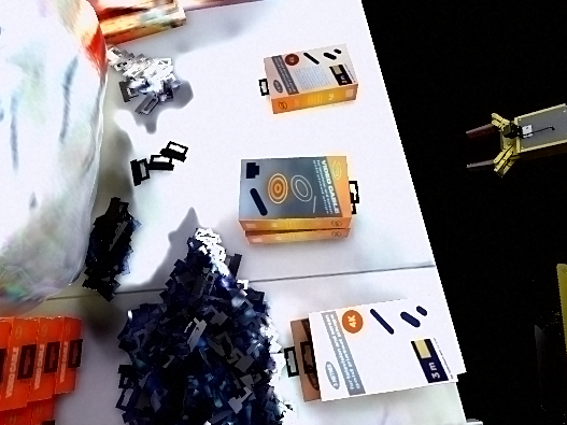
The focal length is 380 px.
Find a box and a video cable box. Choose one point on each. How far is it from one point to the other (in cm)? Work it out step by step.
Box: pixel (315, 74), depth: about 68.2 cm
Video cable box: pixel (314, 207), depth: about 52.9 cm
Gap across the image: about 23.4 cm
Depth gap = 68.2 - 52.9 = 15.3 cm
Total distance = sqrt(gap across the image^2 + depth gap^2) = sqrt(23.4^2 + 15.3^2) = 28.0 cm
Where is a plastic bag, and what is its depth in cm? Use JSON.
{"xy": [1, 180], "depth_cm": 40.2}
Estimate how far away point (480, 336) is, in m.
1.21
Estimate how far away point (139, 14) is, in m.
0.77
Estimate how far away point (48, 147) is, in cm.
48.2
